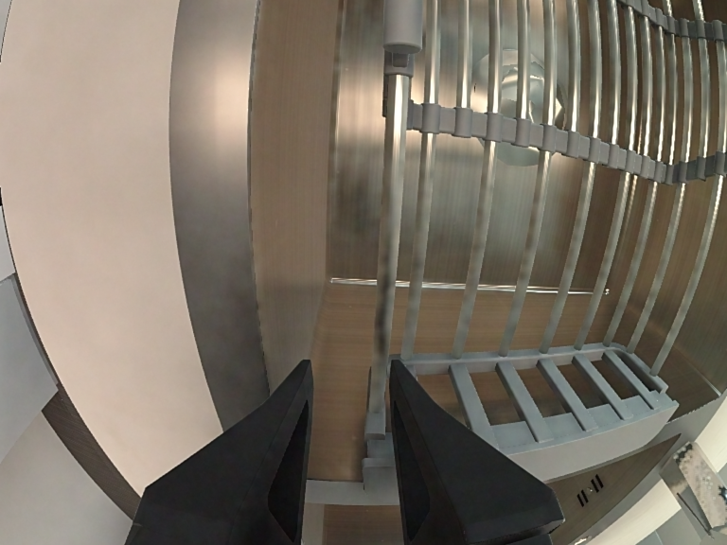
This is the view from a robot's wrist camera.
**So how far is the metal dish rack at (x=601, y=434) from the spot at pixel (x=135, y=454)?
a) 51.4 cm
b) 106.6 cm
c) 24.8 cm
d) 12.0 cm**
c

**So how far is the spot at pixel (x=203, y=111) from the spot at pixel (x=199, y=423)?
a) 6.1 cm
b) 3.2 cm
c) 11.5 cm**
c

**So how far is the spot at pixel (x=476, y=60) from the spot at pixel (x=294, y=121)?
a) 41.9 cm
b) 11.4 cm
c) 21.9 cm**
c

